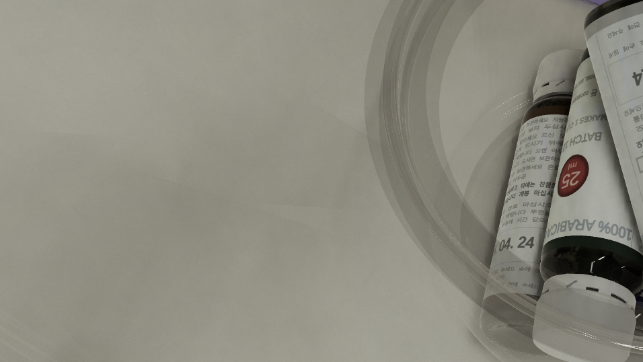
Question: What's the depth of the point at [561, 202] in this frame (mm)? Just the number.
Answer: 273

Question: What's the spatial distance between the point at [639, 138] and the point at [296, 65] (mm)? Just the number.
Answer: 118

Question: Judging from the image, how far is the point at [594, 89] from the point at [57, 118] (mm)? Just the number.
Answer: 152

